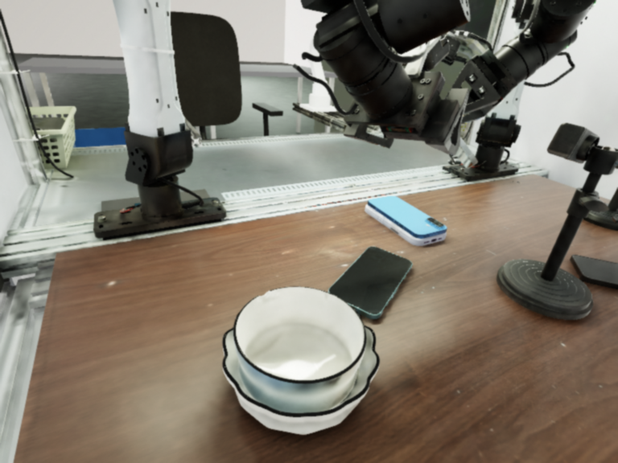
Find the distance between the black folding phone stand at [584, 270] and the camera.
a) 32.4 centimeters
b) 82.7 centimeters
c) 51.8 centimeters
c
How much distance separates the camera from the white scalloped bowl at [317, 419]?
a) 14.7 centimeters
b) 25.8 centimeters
b
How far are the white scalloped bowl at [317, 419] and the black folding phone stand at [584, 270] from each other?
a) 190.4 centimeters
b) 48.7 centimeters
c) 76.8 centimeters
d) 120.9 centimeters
b
